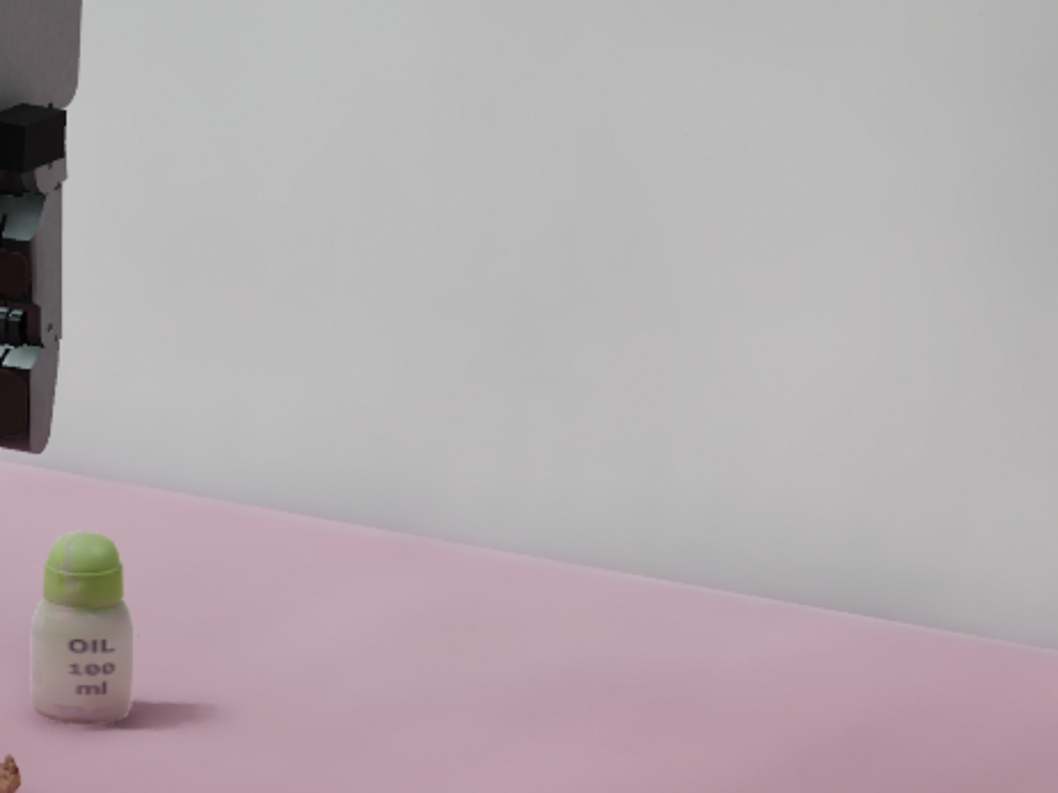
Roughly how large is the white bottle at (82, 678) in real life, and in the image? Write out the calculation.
Actual size ≈ 6.3 cm
Edges: (82, 607), (82, 724)
Size in the image = 724 − 607 = 117 px
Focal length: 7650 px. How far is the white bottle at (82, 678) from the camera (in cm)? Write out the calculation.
Distance = focal length × actual size ÷ size in the image = 7650 × 6.3 ÷ 117 = 411.9 cm
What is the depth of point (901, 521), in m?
4.227
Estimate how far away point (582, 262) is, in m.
4.277
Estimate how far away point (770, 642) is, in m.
4.194
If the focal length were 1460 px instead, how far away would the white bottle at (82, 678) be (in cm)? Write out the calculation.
Distance = focal length × actual size ÷ size in the image = 1460 × 6.3 ÷ 117 = 78.6 cm
